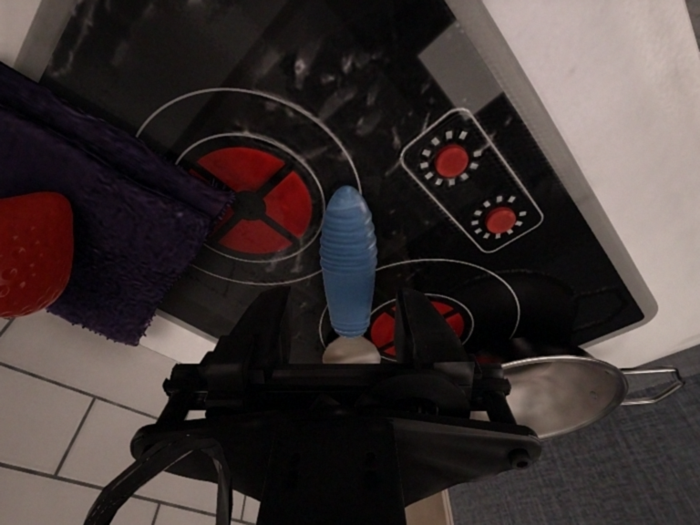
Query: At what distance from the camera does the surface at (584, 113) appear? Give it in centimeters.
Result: 13.4
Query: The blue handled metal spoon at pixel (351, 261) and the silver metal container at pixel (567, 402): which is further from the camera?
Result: silver metal container
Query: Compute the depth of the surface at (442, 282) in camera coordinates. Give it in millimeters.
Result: 185
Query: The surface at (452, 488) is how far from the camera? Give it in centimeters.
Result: 36.5
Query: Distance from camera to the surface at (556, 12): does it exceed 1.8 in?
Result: Yes
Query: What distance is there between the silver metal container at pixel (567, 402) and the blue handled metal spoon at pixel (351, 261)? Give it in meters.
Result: 0.178
